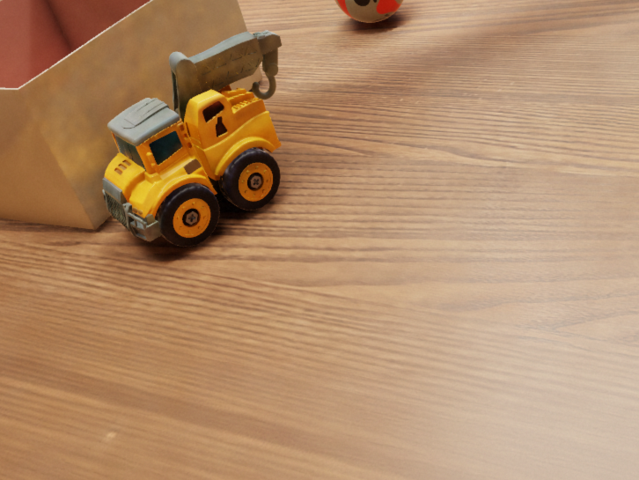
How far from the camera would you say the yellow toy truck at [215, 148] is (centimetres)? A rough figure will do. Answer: 46 cm, roughly.
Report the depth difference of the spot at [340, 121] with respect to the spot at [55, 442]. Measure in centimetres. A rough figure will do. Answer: By about 18 cm.
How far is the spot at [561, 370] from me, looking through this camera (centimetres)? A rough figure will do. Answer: 32 cm from the camera.
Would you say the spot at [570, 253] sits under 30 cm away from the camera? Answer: no
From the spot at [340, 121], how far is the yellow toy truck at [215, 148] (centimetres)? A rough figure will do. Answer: Looks like 11 cm.
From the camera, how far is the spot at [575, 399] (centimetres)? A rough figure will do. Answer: Maybe 31 cm.
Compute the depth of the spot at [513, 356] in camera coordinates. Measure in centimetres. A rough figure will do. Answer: Somewhere near 33 cm.
